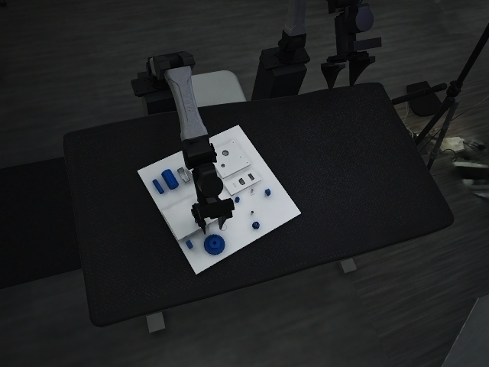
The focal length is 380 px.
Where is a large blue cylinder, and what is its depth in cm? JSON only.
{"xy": [168, 176], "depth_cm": 118.4}
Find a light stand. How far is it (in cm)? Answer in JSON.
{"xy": [454, 100], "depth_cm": 139.0}
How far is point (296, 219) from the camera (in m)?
1.216
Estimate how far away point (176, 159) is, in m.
1.251
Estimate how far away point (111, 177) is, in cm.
120.1
